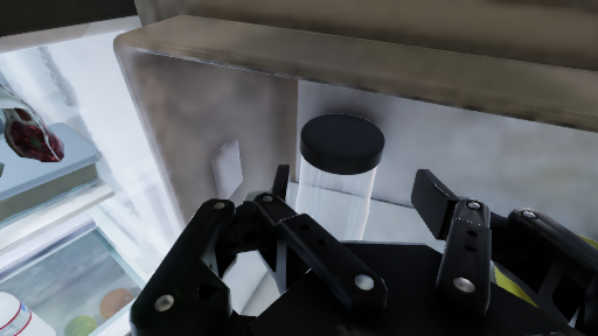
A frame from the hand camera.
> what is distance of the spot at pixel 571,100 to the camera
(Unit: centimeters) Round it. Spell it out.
Seven centimetres.
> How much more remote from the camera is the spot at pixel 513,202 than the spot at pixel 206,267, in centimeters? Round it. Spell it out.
Twelve centimetres.
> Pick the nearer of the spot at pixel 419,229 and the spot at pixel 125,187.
The spot at pixel 419,229.
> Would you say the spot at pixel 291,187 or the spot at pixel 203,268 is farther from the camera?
The spot at pixel 291,187.
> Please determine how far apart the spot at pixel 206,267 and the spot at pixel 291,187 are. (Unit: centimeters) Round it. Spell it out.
Seventeen centimetres.
